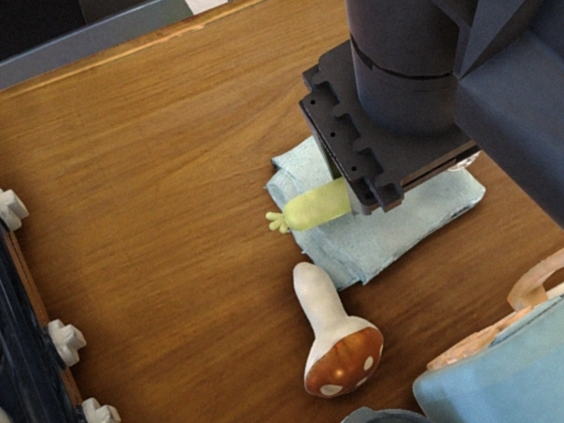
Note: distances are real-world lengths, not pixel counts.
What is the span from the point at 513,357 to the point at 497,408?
27 mm

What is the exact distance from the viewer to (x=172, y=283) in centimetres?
36.6

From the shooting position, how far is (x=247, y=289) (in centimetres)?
36.9

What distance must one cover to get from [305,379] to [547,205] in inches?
7.59

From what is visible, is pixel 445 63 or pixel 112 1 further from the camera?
pixel 112 1

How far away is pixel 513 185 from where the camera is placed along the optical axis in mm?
412

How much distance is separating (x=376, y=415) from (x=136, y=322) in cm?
16.0

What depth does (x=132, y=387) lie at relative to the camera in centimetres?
34.1

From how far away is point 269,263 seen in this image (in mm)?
376

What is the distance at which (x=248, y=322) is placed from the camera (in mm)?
361

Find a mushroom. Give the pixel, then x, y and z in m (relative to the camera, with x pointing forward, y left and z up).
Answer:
(343,364), at (0.312, -0.032, -0.081)

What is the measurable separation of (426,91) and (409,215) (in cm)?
17.3

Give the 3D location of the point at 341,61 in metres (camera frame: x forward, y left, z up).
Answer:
(0.281, -0.028, 0.072)

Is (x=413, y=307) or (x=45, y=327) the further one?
(x=413, y=307)

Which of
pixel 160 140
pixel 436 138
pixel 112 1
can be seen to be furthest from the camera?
pixel 112 1

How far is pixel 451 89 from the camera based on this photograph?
222 millimetres

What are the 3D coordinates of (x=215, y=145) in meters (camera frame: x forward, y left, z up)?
(0.405, 0.046, 0.046)

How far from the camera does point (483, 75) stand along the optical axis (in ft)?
0.535
